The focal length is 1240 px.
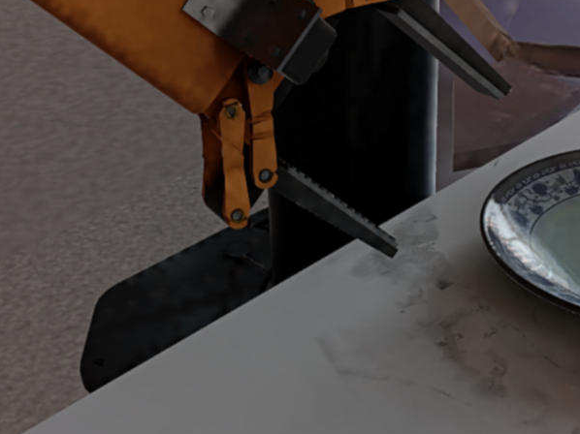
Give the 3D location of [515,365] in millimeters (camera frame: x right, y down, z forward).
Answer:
(114, 75, 630)

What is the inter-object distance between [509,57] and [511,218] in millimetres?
922

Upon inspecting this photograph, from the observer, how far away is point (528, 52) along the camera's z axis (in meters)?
1.603

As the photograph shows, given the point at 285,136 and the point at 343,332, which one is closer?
the point at 343,332

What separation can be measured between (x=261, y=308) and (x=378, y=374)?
0.285 feet

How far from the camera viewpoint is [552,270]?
68.7 centimetres

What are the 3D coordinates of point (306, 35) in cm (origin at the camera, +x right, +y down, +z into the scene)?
(0.6, -6.4, 43.8)

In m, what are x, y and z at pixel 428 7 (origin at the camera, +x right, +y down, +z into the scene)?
(0.055, -0.084, 0.496)

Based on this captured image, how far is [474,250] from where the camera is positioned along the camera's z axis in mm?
726

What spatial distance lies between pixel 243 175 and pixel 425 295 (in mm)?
232

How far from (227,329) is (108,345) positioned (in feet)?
1.983

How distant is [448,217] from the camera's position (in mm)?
759

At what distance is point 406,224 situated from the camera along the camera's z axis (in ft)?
2.475

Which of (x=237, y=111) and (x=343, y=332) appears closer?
(x=237, y=111)

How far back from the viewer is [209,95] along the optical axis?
463 millimetres

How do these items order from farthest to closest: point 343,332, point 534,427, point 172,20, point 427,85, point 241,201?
point 427,85, point 343,332, point 534,427, point 241,201, point 172,20

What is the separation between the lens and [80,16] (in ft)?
1.440

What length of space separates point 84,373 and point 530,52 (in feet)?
2.421

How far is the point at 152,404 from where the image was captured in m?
0.617

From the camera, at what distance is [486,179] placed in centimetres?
79.8

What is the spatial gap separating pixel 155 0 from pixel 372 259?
1.017 feet

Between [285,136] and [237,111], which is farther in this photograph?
[285,136]

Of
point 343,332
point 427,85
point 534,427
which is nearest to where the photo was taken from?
point 534,427
